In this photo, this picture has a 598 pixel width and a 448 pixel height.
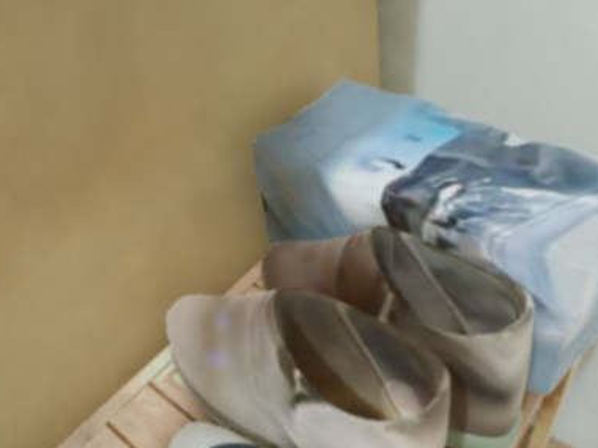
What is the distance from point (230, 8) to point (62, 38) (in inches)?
5.66

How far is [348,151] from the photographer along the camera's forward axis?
409 mm

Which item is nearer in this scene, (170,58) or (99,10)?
(99,10)

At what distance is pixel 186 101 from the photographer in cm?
42.3

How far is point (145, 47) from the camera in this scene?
0.38m

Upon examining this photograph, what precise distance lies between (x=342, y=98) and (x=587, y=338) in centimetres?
27.3

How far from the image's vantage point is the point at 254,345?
321 mm

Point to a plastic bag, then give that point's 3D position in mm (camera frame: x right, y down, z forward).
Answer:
(422, 167), at (87, -40, 384)

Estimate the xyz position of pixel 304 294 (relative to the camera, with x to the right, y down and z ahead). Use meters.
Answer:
(0.003, 0.043, 0.320)

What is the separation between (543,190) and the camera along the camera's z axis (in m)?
0.35

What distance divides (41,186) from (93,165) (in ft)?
0.13

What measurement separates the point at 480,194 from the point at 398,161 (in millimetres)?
68

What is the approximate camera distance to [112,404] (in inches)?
17.52

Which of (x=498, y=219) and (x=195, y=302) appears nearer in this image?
(x=498, y=219)

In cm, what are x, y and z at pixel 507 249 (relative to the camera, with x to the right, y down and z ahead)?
(12.3, 1.5, 32.0)

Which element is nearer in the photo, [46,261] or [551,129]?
[46,261]

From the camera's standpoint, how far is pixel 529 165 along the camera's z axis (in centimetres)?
37.0

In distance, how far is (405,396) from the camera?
1.112 ft
